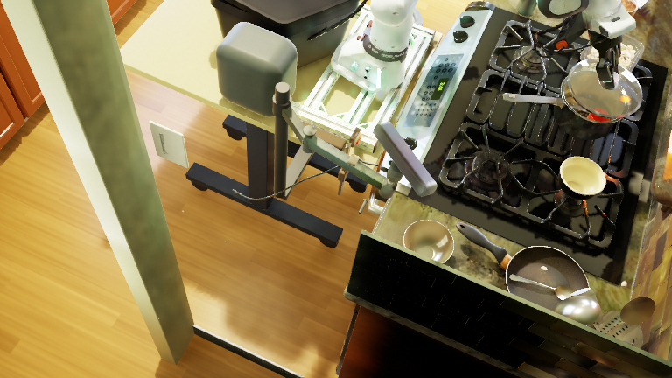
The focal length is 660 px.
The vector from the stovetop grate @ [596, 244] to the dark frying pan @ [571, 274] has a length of 0.10 m.
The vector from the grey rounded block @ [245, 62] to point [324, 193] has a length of 1.10 m.
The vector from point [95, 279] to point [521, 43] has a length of 1.72 m.
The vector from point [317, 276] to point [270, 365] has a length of 0.41 m.
